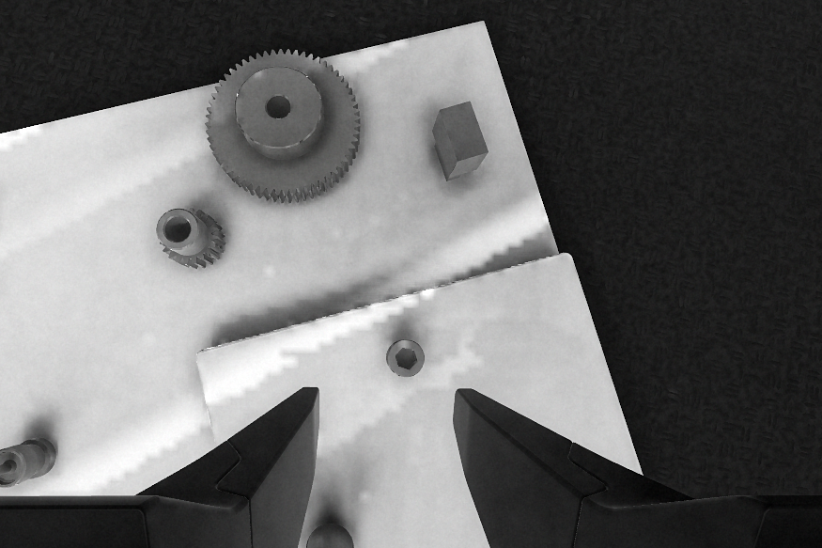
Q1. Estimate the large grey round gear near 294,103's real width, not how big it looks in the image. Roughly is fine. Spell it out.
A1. Six centimetres

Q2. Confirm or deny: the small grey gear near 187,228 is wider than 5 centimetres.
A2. No

